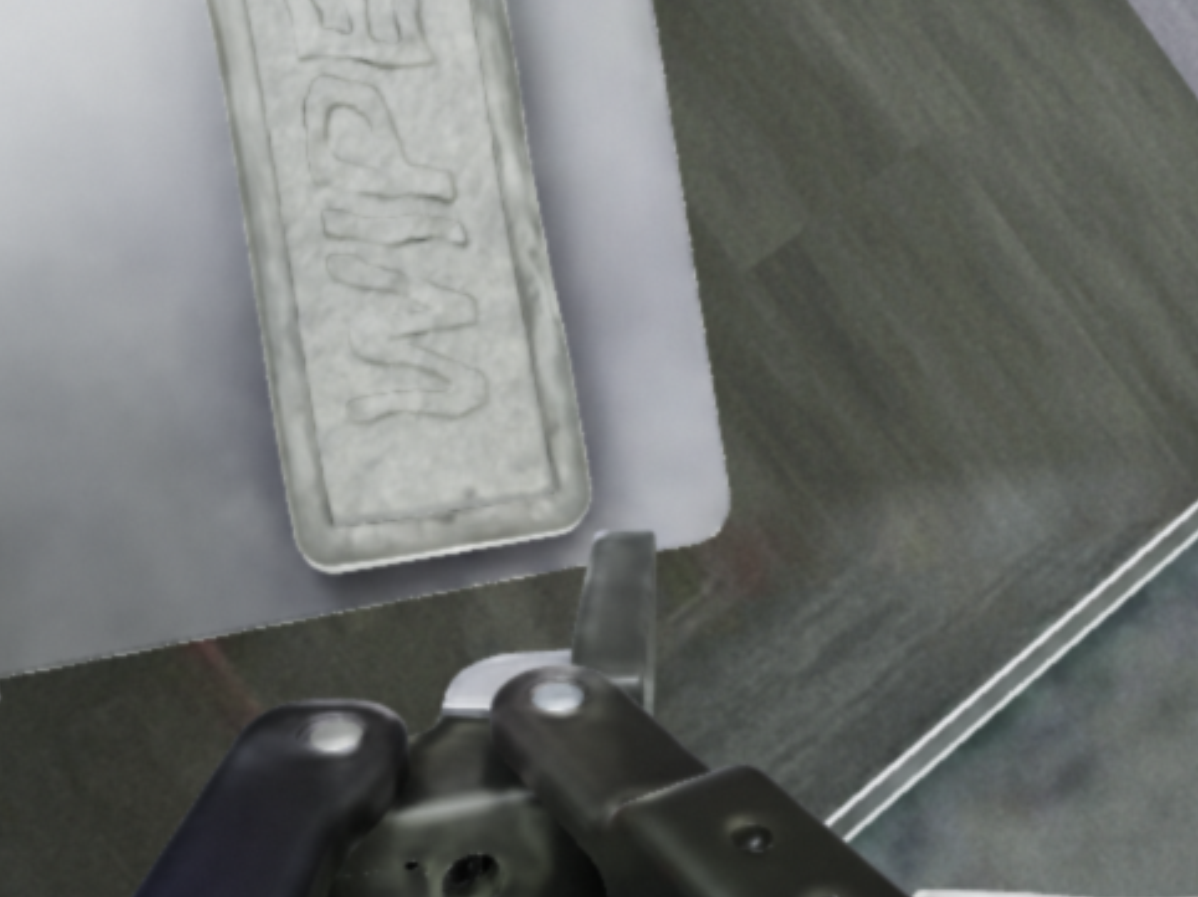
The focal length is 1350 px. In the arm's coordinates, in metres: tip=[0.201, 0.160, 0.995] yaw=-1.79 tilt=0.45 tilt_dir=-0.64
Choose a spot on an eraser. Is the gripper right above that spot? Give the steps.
Eraser: pixel (451, 274)
Going straight down, the gripper lands at: (502, 533)
Error right in the image ~ -0.062 m
Error up in the image ~ 0.049 m
Image right, in the arm's axes = (cos(yaw), sin(yaw)) = (cos(-1.79), sin(-1.79)) = (-0.217, -0.976)
Image up, in the arm's axes = (-sin(yaw), cos(yaw)) = (0.976, -0.217)
Move = error right * image right + error up * image up = -0.062 * (-0.217, -0.976) + 0.049 * (0.976, -0.217) = (0.061, 0.050) m
Target = tip + move = (0.201, 0.160) + (0.061, 0.050) = (0.262, 0.210) m
Length of the move = sqrt(0.061**2 + 0.050**2) = 0.079 m
Lined up (within 0.02 m)? 0.079 >= 0.02, so no
